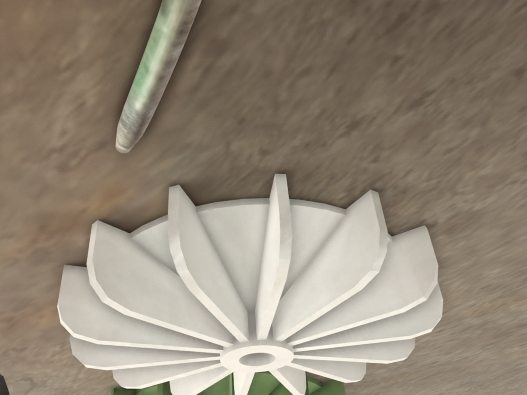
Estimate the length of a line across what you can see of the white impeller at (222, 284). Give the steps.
Real span ≈ 9.5 cm
Opposite edges: (60, 284), (438, 284)
Apparent span = 438 − 60 = 378 px
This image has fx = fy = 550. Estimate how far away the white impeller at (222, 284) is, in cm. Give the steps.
Depth = focal length × real span ÷ apparent span = 550 × 9.5 ÷ 378 = 13.8 cm
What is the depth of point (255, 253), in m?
0.135
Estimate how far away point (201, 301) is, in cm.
12.3
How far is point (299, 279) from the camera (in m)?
0.141
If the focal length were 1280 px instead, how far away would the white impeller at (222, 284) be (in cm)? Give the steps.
Depth = focal length × real span ÷ apparent span = 1280 × 9.5 ÷ 378 = 32.2 cm
